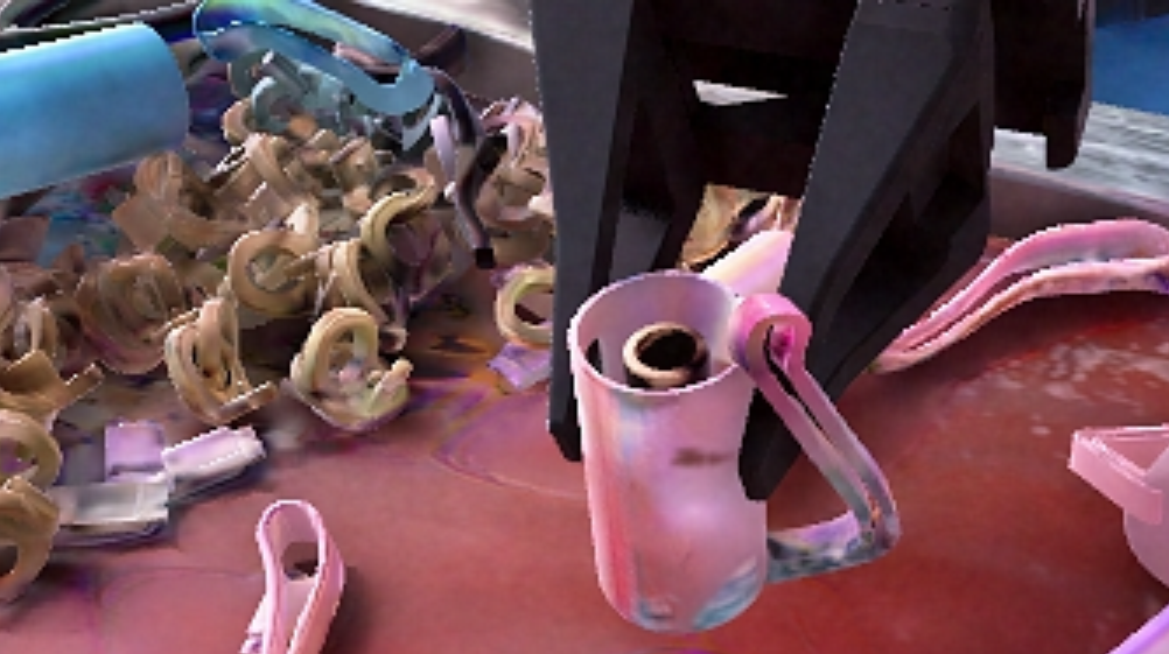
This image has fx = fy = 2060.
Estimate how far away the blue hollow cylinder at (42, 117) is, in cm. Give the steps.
Physical span: about 3.0 cm
Edges: (25, 49), (59, 183)
Apparent span = sqrt((59 - 25)^2 + (183 - 49)^2) = 138 px
Distance from the camera = focal length * physical span / apparent span = 2060 * 3.0 / 138 = 44.8 cm
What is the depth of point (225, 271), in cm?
49.4
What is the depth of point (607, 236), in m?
0.35
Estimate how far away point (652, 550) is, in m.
0.35
